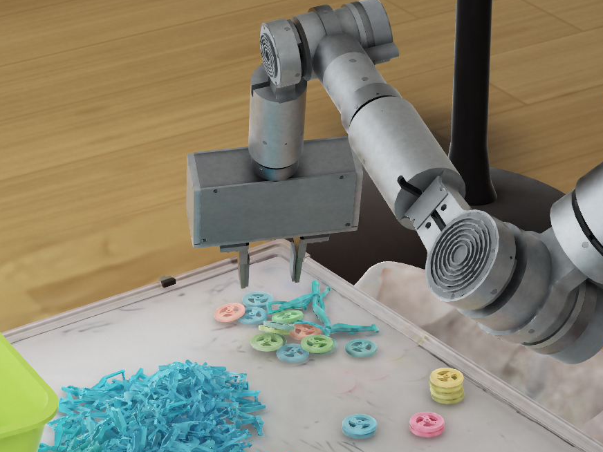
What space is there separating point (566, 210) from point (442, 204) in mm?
104

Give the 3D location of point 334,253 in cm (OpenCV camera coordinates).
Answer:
(4.6, 3.8, 354.0)

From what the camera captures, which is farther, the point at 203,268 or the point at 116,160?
the point at 116,160

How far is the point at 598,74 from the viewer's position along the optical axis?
13.683 feet

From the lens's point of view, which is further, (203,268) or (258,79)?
(203,268)

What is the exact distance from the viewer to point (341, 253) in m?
3.537

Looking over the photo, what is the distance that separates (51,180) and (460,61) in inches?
26.02

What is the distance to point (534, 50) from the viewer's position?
13.977 feet

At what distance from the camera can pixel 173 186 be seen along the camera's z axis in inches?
149.21

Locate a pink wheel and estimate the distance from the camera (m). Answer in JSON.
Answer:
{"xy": [440, 420], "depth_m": 2.263}

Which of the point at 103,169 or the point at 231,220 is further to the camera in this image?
the point at 103,169

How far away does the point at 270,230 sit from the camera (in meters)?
2.290

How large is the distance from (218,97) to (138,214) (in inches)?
17.09

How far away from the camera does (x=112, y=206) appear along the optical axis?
3729mm

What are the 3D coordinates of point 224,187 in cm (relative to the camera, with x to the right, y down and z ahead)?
(-6.7, -3.4, 223.2)

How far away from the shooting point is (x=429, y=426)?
2254 millimetres

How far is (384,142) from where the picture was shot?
1996 mm

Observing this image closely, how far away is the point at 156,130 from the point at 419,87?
0.449m
